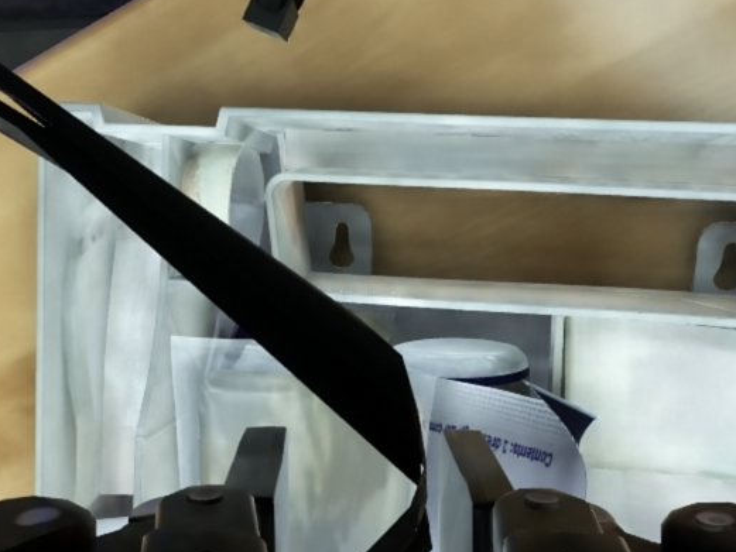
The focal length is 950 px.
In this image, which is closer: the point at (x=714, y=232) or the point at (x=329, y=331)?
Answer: the point at (x=329, y=331)
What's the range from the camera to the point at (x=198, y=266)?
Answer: 9.2 centimeters
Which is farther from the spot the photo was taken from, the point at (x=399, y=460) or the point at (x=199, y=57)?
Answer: the point at (x=199, y=57)
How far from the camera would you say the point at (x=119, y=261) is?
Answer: 25.0 centimeters
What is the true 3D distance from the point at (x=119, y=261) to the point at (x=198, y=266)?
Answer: 16.6 centimeters
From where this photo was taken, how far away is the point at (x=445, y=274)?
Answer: 24.6 centimeters
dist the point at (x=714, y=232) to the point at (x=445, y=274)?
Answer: 6.6 centimeters
